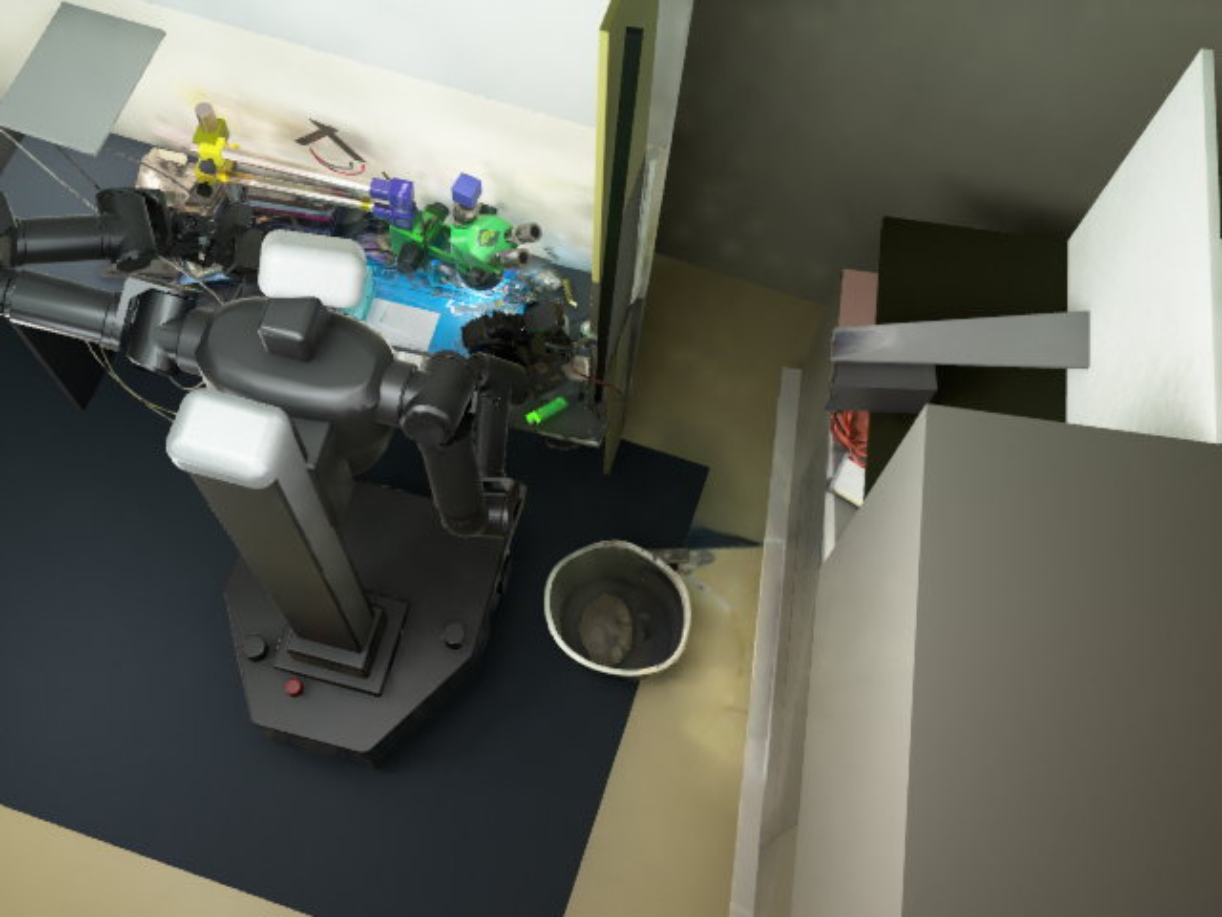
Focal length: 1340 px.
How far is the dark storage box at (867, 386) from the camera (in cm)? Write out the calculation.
True size ≈ 19.8 cm
Edge pixels: (828, 385), (937, 389)
Size in the image = √((937 − 828)² + (389 − 385)²) = 109 px
Depth = focal length × true size / size in the image = 1340 × 19.8 / 109 = 243.4 cm
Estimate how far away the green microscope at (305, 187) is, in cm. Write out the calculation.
True size ≈ 45.8 cm
Edge pixels: (190, 144), (423, 233)
Size in the image = √((423 − 190)² + (233 − 144)²) = 249 px
Depth = focal length × true size / size in the image = 1340 × 45.8 / 249 = 246.5 cm
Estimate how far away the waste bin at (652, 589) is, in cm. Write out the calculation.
True size ≈ 34.0 cm
Edge pixels: (544, 611), (690, 611)
Size in the image = 690 − 544 = 146 px
Depth = focal length × true size / size in the image = 1340 × 34.0 / 146 = 312.1 cm
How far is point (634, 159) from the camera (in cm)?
221.2
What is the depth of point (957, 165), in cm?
296.7
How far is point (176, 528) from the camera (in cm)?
334.6
